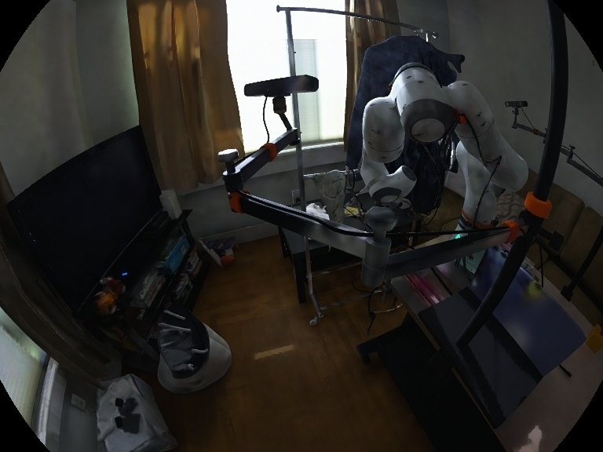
Could you tell me how far apart pixel 134,153 and pixel 175,368 really are?
=> 47.9 inches
Which has the larger distance to the camera, pixel 498,276 or the clothes rack @ 286,10?
=> the clothes rack @ 286,10
Tell me which of pixel 235,267 and pixel 75,262 sits nearer to the lens.
=> pixel 75,262
I'm wondering how far the cloth @ 333,184 is from the light grey basket @ 195,348.
=> 38.7 inches
How much distance separates the camera from the cloth @ 333,184?
=> 41.5 inches
nearer the camera? pixel 464,180 or the light grey basket @ 195,348
=> the light grey basket @ 195,348
Depth estimate for pixel 175,368, please.
=> 30.6 inches
